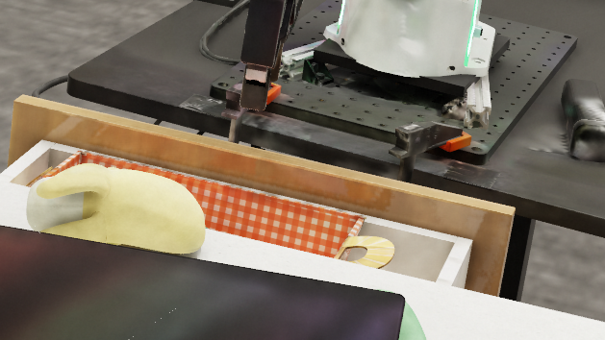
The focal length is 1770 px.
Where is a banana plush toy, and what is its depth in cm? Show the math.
Position in the image: (76, 201)
Endpoints: (29, 191), (204, 220)
Apparent size = sqrt((204 - 29)^2 + (220 - 191)^2) = 177 px
Physical size: about 12.3 cm
Depth = focal length * physical size / apparent size = 1770 * 12.3 / 177 = 123.0 cm
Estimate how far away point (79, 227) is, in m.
1.21
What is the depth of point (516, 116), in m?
1.92
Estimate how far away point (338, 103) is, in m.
1.86
